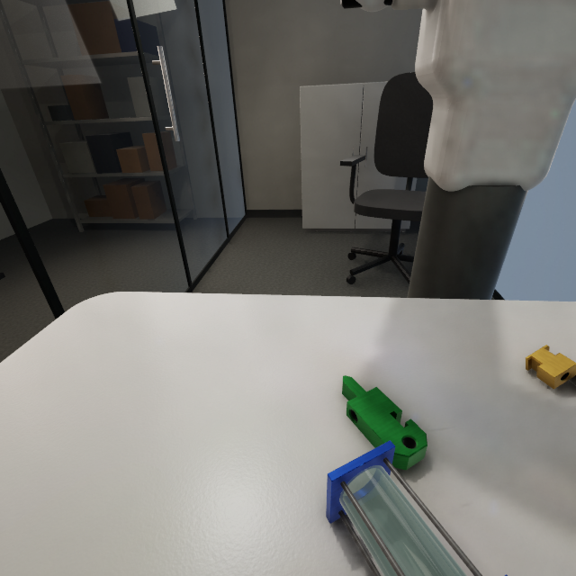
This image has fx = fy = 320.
Give the depth of the green block near (x=381, y=414) relative to the camera. ~10.0 inches
Give the depth of the cylinder near (x=403, y=553) relative to the camera. ~6.2 inches
Give the depth of pixel (x=87, y=301) relative to the camera. ~18.2 inches
Give the depth of pixel (x=459, y=245) relative to the camera. ~23.7 inches
Give the depth of pixel (x=490, y=452) relative to the camera. ~9.5 inches
Give the depth of pixel (x=425, y=435) relative to the camera. ~9.3 inches
How far does pixel (x=417, y=301) lie from the point of view of this shot? ~16.7 inches
Am I right that pixel (x=308, y=562) is closer to the camera than pixel (x=64, y=325), or not? Write 1 for yes and 0 for no. 1
